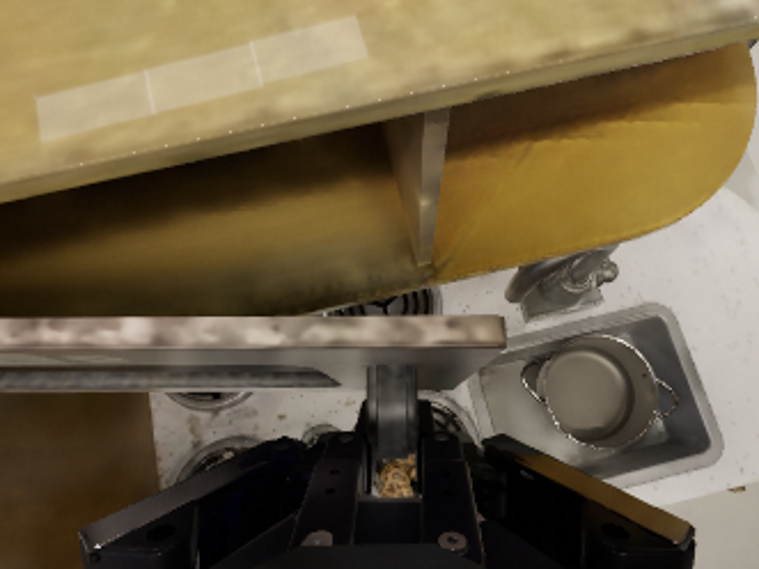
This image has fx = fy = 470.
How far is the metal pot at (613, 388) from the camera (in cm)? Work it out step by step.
Actual size ≈ 13.6 cm
Edge pixels: (551, 426), (642, 355)
Apparent size = √((642 − 551)² + (426 − 355)²) = 115 px
Distance = focal length × actual size / apparent size = 470 × 13.6 / 115 = 55.6 cm
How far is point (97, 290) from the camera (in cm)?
29.6
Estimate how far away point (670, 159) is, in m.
0.313
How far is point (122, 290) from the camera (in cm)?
29.6
